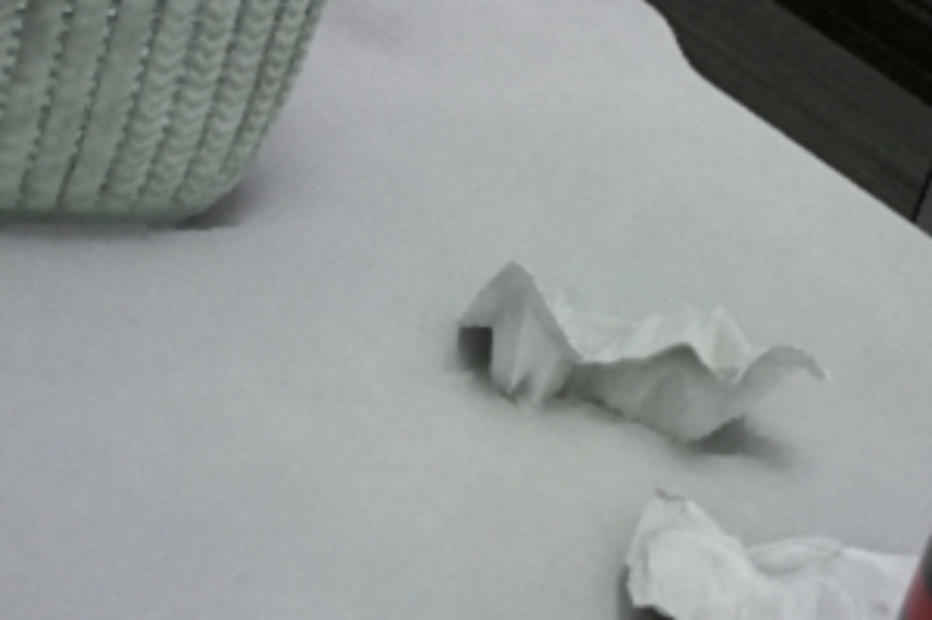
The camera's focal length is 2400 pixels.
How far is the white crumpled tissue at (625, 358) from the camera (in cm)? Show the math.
True size ≈ 8.0 cm
Opposite edges: (455, 322), (769, 389)
Size in the image = sqrt((769 - 455)^2 + (389 - 322)^2) = 321 px
Depth = focal length * true size / size in the image = 2400 * 8.0 / 321 = 59.8 cm
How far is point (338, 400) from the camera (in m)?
0.572
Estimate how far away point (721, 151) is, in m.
0.777
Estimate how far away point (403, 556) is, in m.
0.523
